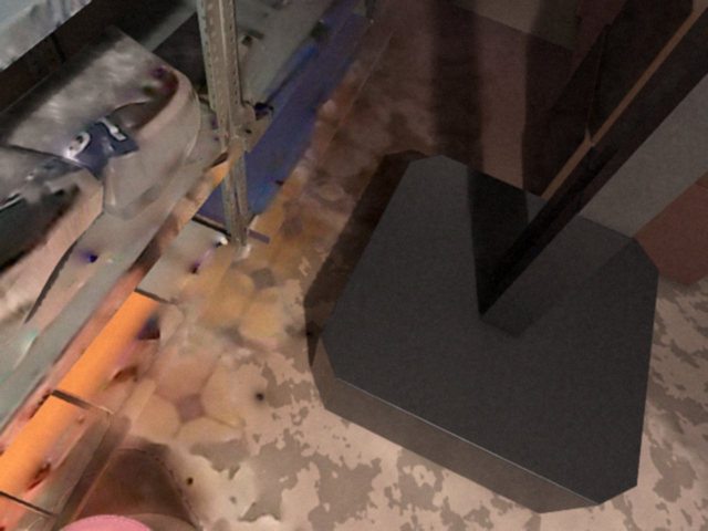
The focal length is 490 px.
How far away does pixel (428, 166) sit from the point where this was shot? 114.4 centimetres
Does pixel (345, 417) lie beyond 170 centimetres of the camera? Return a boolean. false
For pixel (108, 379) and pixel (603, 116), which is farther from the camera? pixel (603, 116)
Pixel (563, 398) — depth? 90.7 centimetres
